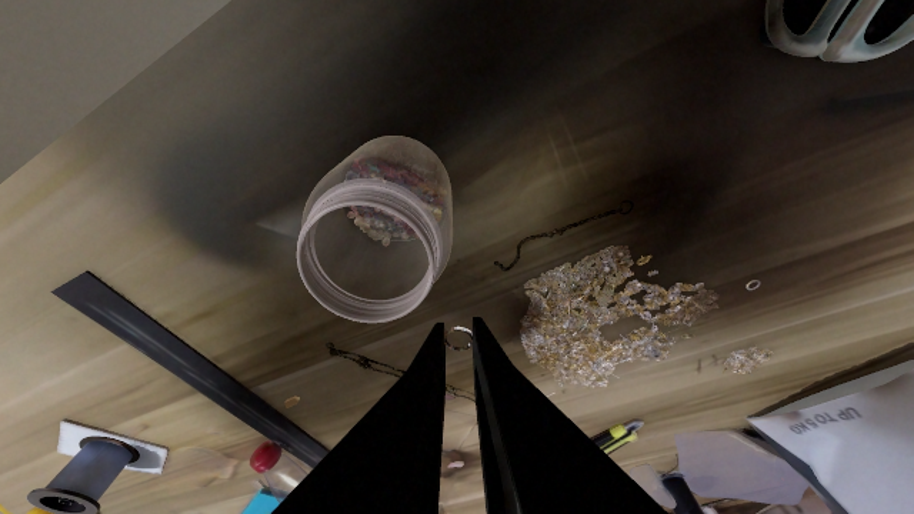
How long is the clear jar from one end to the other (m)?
I'd guess 0.100 metres.

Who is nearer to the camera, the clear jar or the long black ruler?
Closer: the clear jar

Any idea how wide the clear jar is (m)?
My estimate is 0.067 metres.

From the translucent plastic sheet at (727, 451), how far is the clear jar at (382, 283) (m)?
They're about 0.536 metres apart.

